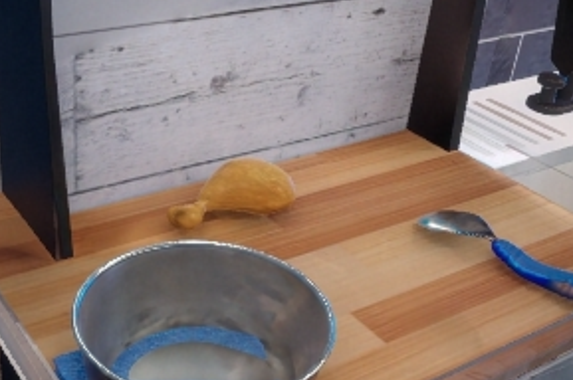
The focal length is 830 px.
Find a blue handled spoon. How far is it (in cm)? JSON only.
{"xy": [460, 224], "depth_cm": 51.9}
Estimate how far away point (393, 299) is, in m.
0.47
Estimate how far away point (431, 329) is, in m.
0.45
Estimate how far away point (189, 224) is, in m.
0.51
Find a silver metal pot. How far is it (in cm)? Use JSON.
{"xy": [288, 317], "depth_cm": 40.6}
